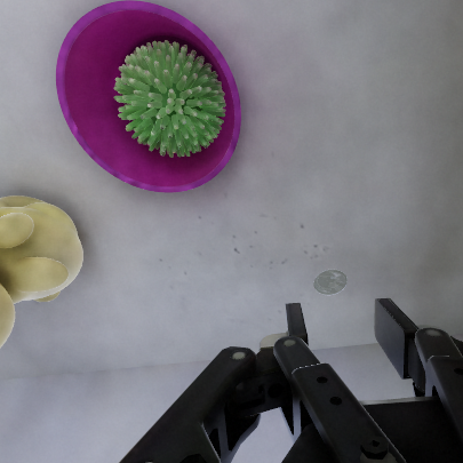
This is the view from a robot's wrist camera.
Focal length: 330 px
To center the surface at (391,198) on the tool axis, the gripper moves 3 cm to the right and 6 cm up.
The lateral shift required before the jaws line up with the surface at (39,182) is 14 cm to the left.
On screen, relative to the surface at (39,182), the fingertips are lower.
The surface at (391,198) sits 7 cm from the gripper's fingertips.
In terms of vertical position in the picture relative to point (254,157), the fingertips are further down.
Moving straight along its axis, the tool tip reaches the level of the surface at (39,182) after 1 cm.
